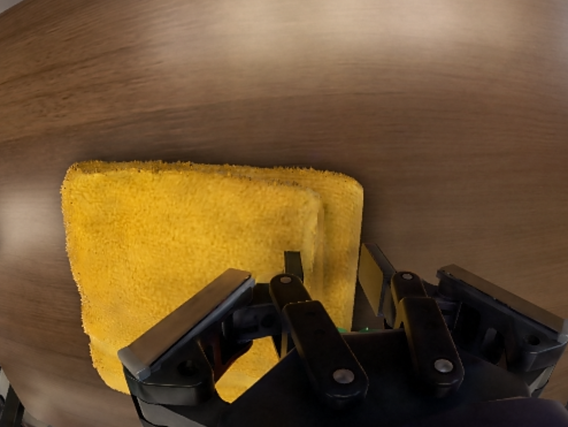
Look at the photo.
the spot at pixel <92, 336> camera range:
8.1 inches
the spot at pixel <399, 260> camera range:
7.4 inches
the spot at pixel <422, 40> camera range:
5.9 inches
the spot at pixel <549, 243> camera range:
6.8 inches
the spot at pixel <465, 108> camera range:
6.2 inches
